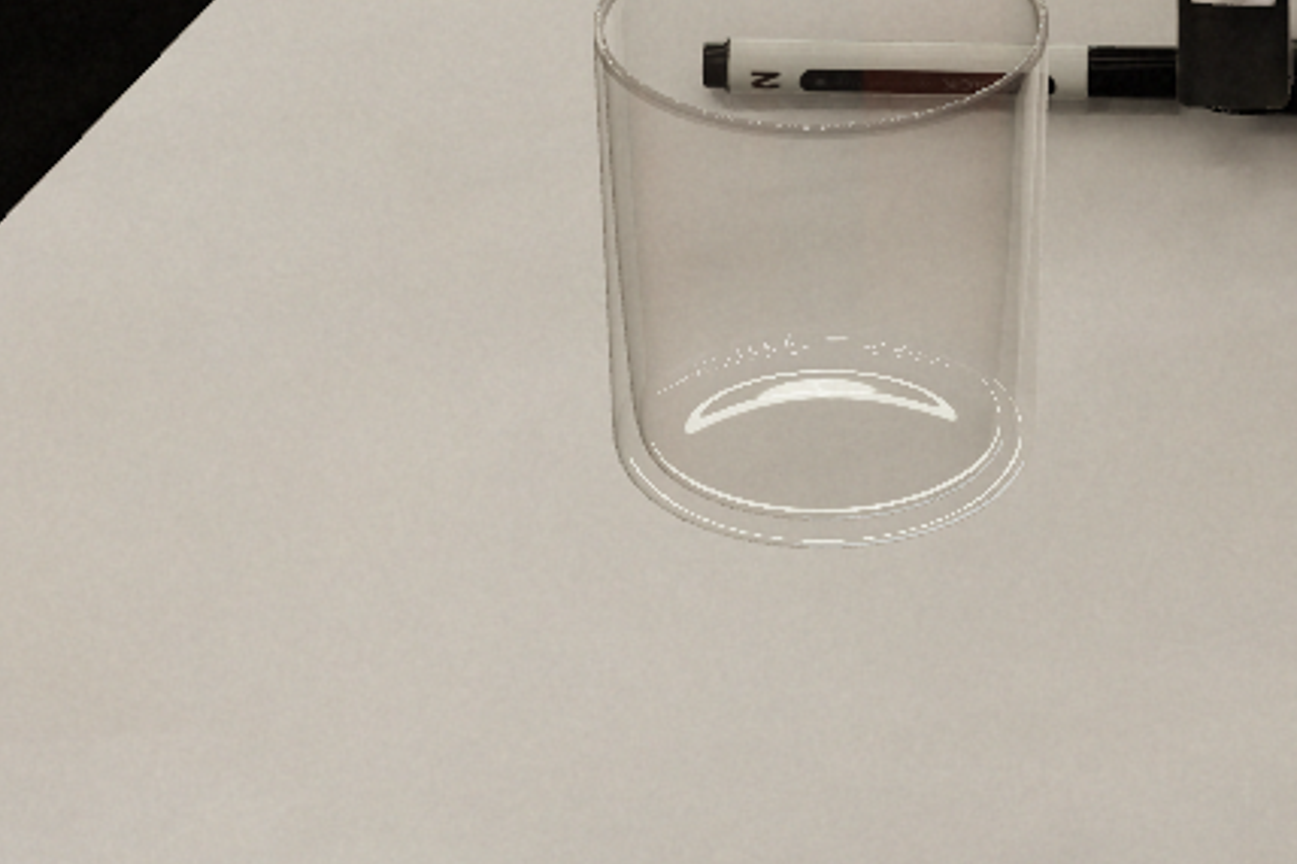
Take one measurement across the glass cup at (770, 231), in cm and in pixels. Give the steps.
Physical size ≈ 7.8 cm
Edge pixels: (603, 231), (1041, 231)
Apparent size = 1041 - 603 = 438 px
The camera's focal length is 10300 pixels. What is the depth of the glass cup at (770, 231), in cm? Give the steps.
Distance from the camera = focal length * physical size / apparent size = 10300 * 7.8 / 438 = 183.4 cm
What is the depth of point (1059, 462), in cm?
187.7
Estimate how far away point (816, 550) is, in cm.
185.0
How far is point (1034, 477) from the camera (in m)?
1.872
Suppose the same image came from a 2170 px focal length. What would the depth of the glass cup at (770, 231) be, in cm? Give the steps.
Distance from the camera = focal length * physical size / apparent size = 2170 * 7.8 / 438 = 38.6 cm
